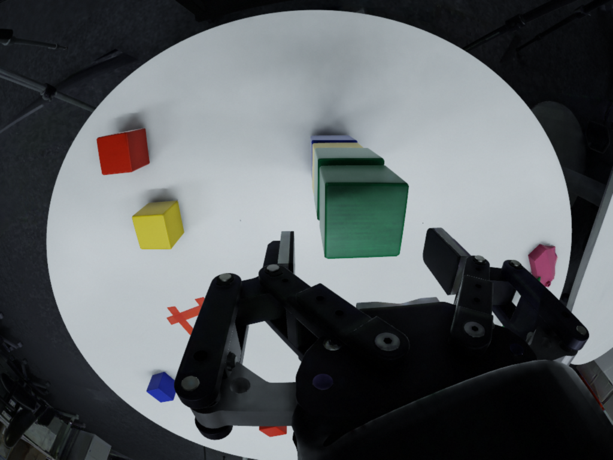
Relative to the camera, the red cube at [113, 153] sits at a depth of 283 mm.
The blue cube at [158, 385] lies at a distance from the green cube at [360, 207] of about 588 mm.
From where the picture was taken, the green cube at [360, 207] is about 163 mm away.
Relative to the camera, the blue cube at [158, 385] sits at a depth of 492 mm.
